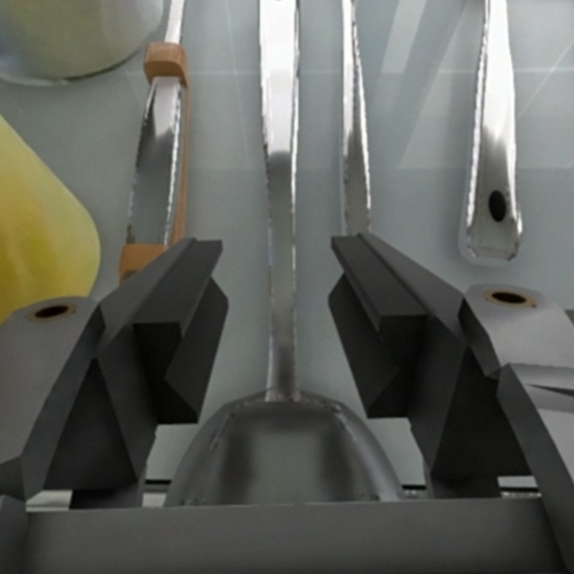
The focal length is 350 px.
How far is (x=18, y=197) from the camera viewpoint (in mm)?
130

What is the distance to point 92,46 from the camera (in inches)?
9.01

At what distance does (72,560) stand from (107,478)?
34mm

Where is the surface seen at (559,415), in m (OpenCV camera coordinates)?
(0.021, 0.011, 0.026)

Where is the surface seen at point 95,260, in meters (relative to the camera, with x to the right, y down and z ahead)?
(-0.096, -0.005, 0.175)

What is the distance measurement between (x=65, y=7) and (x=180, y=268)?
0.690 feet

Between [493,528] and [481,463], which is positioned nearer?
[493,528]

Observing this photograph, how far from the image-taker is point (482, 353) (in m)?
0.039

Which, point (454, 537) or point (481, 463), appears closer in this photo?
point (454, 537)

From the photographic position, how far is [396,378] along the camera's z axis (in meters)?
0.059

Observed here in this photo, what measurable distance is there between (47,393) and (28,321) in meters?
0.018

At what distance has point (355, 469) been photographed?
130 millimetres

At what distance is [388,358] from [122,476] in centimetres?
4.9

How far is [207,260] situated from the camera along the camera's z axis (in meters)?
0.085

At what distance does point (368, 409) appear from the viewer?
0.061m

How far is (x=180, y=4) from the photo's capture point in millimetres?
234
